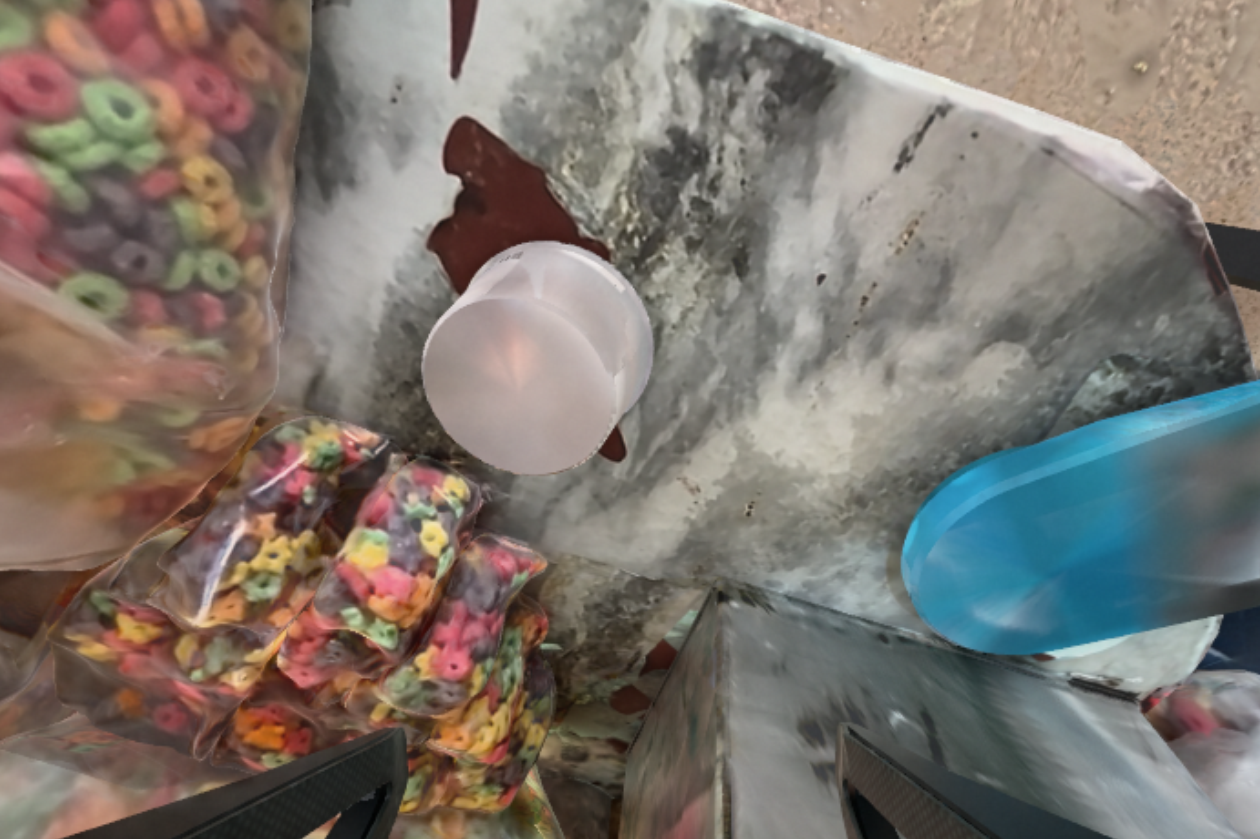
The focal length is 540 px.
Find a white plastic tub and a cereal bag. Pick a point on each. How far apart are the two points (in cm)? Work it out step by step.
White plastic tub: at (526, 372), depth ≈ 24.0 cm
Cereal bag: at (316, 520), depth ≈ 31.1 cm
Difference in the image plane ≈ 15.7 cm
Depth difference = 31.1 - 24.0 = 7.1 cm
Distance = sqrt(difference in the image plane^2 + depth difference^2) = sqrt(15.7^2 + 7.1^2) = 17.2 cm
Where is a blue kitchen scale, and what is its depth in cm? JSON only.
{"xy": [1115, 515], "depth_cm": 29.2}
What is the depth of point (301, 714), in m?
0.333
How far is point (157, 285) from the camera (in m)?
0.214
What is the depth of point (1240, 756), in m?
0.419
